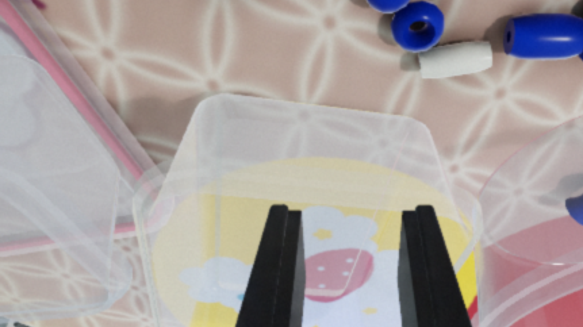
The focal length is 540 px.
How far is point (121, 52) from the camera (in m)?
0.185
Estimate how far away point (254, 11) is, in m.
0.174
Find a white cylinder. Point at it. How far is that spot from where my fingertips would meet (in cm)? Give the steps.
Where the fingertips would meet: at (351, 244), depth ≈ 13.0 cm
White cylinder: at (461, 62), depth ≈ 18.0 cm
Ahead = object depth - fingertip depth = 18.0 - 13.0 = 5.0 cm
Right of the fingertips ≈ 3.7 cm
Down from the fingertips ≈ -5.6 cm
Straight-line distance = sqrt(ahead^2 + right^2 + down^2) = sqrt(5.0^2 + 3.7^2 + (-5.6)^2) = 8.4 cm
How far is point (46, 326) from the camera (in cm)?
34.9
